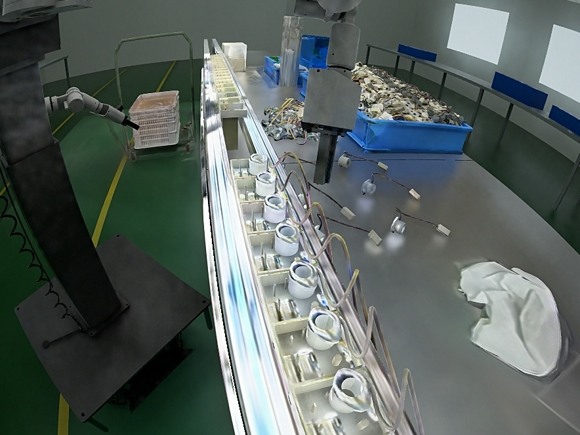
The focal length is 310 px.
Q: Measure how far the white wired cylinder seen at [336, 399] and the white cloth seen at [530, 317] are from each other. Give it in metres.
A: approx. 0.373 m
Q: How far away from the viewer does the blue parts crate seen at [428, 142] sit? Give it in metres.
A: approx. 0.813 m
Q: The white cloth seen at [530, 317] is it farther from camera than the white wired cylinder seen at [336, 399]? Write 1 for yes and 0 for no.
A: 1
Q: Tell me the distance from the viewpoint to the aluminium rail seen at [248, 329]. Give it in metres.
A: approx. 0.216 m
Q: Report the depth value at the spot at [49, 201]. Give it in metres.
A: approx. 0.555 m
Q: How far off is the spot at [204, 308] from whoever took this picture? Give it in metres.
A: approx. 0.921 m
